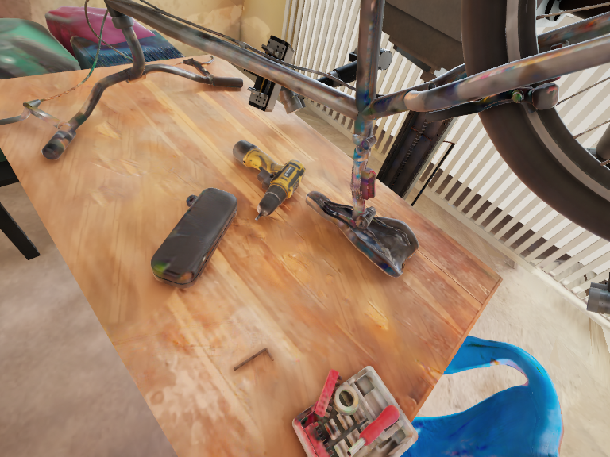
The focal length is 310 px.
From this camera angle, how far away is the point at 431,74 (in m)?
0.88

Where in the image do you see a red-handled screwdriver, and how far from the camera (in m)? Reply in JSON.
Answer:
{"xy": [389, 410], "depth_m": 0.446}

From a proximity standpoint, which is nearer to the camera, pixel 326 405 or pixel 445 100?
pixel 445 100

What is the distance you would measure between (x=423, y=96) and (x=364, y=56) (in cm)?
11.3

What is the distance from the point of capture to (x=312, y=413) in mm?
446

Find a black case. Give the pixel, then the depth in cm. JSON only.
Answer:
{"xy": [209, 214], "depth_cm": 59.8}

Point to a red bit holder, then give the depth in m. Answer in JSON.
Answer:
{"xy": [332, 379], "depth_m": 0.458}

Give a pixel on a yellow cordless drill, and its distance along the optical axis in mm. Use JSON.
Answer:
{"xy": [277, 182], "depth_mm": 688}

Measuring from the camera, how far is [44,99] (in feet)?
2.43

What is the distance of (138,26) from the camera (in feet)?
4.14

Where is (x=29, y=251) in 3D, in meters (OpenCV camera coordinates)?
(-1.148, 0.094, 1.274)

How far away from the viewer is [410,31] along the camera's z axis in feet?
2.16

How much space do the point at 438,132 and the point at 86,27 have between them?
1.35 meters

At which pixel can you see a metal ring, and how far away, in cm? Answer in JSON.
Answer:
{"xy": [353, 406], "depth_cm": 43.6}

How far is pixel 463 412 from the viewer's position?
624 mm

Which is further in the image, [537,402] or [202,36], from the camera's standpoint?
[202,36]

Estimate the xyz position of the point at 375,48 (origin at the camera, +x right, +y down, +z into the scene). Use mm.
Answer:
(98, -250, 424)

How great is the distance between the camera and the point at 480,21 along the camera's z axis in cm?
33.0

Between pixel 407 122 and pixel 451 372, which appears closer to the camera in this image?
pixel 451 372

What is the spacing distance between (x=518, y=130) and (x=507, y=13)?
0.13 m

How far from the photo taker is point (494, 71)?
31.6cm

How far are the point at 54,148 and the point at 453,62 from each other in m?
0.85
